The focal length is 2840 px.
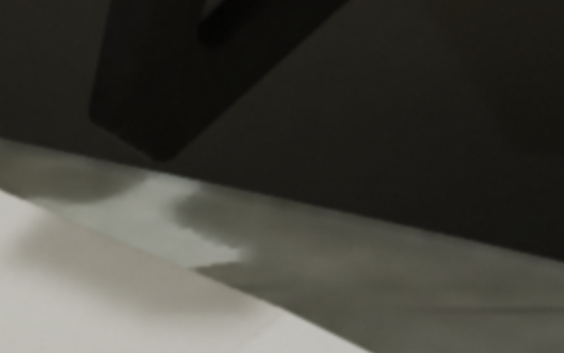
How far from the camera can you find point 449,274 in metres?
0.36

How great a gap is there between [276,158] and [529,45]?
0.343 ft

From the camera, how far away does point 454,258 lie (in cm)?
36.5

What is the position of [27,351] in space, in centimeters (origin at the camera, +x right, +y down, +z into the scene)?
(-2.7, 1.9, 30.5)

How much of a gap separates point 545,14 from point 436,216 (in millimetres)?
146

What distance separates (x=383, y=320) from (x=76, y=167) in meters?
0.07

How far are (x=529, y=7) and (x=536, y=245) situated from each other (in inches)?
6.37

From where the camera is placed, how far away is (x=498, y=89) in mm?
635

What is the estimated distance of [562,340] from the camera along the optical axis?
34.1cm

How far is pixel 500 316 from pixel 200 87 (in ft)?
0.15

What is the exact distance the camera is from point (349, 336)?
339mm

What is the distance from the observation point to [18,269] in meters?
0.32

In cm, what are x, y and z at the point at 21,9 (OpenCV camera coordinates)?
(-6.2, -4.0, 67.8)

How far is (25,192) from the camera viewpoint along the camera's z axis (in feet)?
1.25

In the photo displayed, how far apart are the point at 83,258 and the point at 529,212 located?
25.5cm

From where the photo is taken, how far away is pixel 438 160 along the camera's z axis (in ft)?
1.93

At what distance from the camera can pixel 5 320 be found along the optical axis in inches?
12.23

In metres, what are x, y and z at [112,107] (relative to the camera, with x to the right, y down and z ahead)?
(-0.021, -0.008, 0.343)
